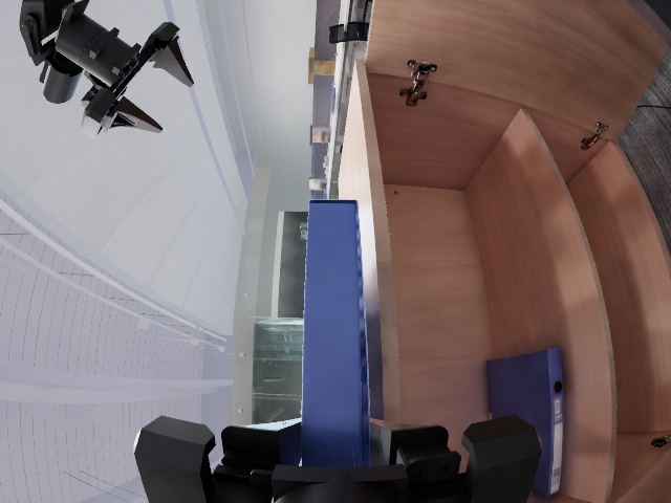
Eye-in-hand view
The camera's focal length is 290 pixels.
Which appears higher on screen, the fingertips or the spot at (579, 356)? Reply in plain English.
The spot at (579, 356) is higher in the picture.
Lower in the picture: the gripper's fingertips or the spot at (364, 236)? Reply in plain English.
The gripper's fingertips are lower in the picture.
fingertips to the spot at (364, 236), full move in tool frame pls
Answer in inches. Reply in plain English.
The fingertips will meet the spot at (364, 236) after a gripper-frame move of 1 inch to the right, 7 inches up and 8 inches forward.
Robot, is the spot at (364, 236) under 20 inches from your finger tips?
yes
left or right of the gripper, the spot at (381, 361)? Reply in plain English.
Hmm, right.
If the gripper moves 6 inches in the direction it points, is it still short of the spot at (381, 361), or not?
no
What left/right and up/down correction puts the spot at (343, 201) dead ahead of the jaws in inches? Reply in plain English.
About 0 inches to the right and 6 inches up.
